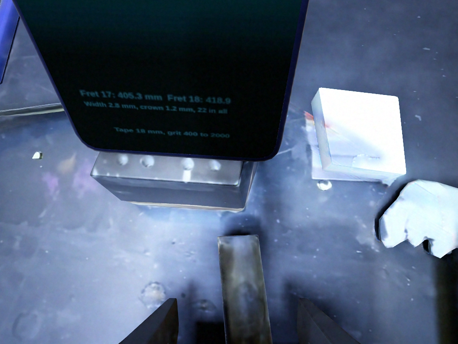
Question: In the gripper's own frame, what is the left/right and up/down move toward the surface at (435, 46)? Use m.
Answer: Aligning the claw with the surface at (435, 46) in the gripper's own frame takes 0.125 m to the right and 0.107 m up.

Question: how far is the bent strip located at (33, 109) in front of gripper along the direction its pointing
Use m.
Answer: Roughly 0.070 m.

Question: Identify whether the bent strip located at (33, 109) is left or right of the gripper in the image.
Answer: My answer: left.

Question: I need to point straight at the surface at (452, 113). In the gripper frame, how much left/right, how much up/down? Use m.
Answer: The sideways and vertical offset from the gripper's axis to the surface at (452, 113) is 0.129 m to the right and 0.067 m up.

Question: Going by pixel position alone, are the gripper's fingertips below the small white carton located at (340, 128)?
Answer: Yes.

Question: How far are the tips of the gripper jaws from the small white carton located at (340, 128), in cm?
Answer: roughly 10.3 cm

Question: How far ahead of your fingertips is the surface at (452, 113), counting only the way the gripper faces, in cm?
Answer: Roughly 8.5 cm.

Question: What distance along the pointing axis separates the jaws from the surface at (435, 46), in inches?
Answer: Estimated 4.2 in.

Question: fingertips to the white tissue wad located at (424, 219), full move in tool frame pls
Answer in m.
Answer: Go 0.094 m to the right, 0.018 m up and 0.043 m forward.

